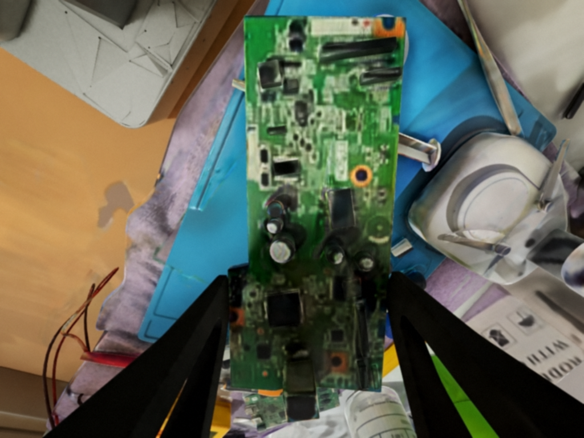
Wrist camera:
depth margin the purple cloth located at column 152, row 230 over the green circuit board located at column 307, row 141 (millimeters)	95
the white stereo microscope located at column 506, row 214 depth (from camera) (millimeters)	193
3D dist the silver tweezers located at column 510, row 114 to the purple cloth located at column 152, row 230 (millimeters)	273
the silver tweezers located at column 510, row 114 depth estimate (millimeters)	177
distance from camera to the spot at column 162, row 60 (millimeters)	576
